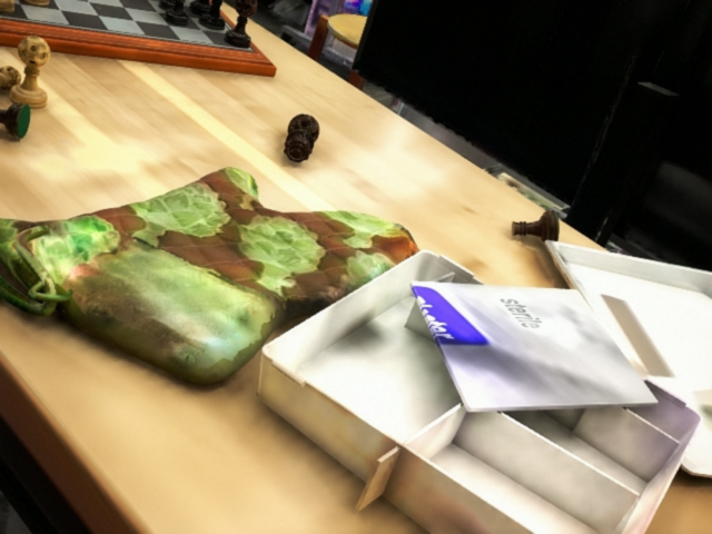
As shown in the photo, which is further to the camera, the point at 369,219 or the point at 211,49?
the point at 211,49

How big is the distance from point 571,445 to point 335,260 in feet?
0.669

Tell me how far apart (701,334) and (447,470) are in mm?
368

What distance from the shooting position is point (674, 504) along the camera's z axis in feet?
1.765

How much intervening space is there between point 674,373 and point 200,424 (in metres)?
0.404

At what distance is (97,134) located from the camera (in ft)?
2.337

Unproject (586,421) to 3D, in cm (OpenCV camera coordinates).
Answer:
(15.3, 10.2, 55.3)

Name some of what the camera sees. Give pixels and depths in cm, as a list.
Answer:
- white packet (526, 352): 54.6 cm
- broken dark brown chessman (550, 217): 78.8 cm
- black chessman (233, 39): 94.5 cm

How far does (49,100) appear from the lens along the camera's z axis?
0.736 metres

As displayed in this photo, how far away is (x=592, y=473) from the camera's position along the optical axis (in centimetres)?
47.7

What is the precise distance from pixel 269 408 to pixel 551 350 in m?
0.194

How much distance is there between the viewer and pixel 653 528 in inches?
20.14

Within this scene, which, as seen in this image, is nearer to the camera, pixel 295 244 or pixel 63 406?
pixel 63 406

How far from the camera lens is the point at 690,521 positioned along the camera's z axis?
0.529 metres

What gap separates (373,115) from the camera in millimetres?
964

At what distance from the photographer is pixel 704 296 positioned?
82.2 centimetres

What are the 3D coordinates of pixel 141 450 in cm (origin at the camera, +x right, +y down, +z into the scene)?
(-11.2, 9.6, 43.6)

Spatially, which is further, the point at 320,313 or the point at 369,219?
the point at 369,219
